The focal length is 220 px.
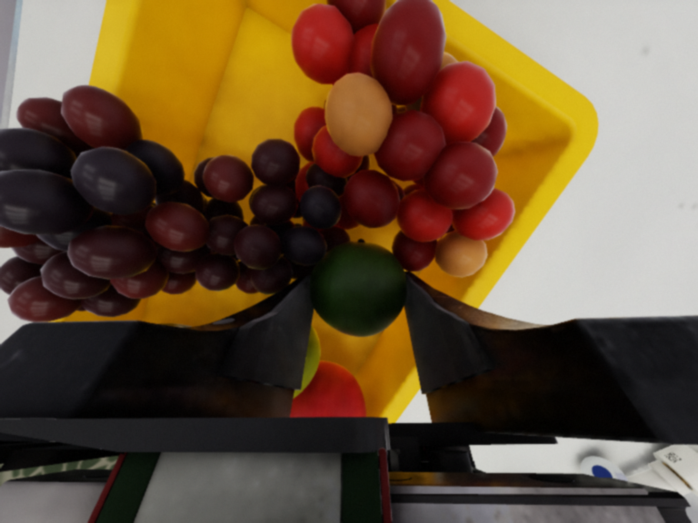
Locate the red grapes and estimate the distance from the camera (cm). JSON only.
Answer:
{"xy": [443, 169], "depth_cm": 8.6}

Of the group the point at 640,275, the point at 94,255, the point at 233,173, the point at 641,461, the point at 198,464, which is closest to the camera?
the point at 198,464

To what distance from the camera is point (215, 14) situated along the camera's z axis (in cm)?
13.5

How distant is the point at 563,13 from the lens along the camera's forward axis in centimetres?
15.5

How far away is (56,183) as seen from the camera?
0.236ft

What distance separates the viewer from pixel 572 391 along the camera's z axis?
3.2 centimetres

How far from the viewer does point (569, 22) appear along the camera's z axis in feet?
0.511

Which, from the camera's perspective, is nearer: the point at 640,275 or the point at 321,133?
the point at 321,133

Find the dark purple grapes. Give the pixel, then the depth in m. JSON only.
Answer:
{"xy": [79, 162], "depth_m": 0.070}

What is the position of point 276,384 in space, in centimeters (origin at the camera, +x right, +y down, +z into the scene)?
(-2.7, 4.7, 8.2)

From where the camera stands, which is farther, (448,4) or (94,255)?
(448,4)

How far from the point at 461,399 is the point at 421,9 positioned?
12.5 cm

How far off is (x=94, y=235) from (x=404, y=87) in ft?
0.412

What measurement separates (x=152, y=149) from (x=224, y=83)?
0.111 meters

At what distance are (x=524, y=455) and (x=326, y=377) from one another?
10.92 inches

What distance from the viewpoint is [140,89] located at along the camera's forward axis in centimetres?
11.9

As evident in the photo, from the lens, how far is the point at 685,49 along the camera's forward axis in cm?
16.0

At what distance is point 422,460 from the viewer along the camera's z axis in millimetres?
83

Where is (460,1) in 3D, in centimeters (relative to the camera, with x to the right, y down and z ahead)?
(7.9, -18.4, 15.3)

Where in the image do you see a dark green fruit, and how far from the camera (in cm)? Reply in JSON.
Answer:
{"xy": [370, 288], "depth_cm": 11.1}
